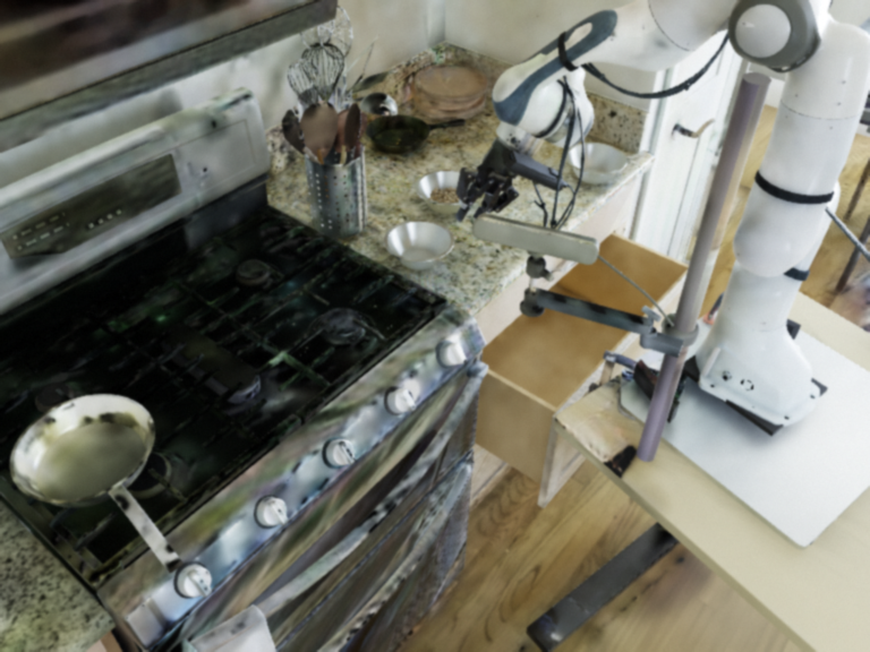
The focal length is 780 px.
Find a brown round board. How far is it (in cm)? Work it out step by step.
Pixel: (471, 87)
Endpoints: (414, 83), (488, 83)
Apparent span = 488 - 414 = 74 px
Physical span ≈ 19.0 cm
Distance from the camera = focal length * physical span / apparent span = 780 * 19.0 / 74 = 200.3 cm
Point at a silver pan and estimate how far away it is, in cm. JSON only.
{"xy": [62, 439], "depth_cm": 118.3}
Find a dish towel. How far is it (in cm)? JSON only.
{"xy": [252, 643], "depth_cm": 112.9}
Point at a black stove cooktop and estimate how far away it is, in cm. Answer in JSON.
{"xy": [154, 276], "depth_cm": 150.5}
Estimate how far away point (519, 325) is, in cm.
210.3
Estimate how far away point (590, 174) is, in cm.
176.3
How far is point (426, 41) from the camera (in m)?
2.083
